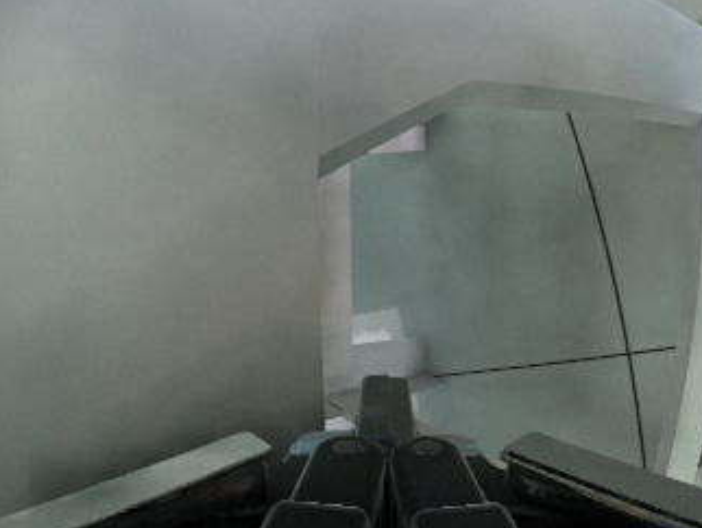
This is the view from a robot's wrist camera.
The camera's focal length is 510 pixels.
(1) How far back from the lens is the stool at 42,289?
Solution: I'd say 7.9 cm.
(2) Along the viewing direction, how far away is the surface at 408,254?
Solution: Close to 59.6 cm.
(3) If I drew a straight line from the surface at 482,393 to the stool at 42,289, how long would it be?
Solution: ~49.2 cm
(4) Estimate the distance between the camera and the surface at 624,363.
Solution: Close to 37.4 cm.
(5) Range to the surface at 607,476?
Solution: Maybe 6.2 cm.
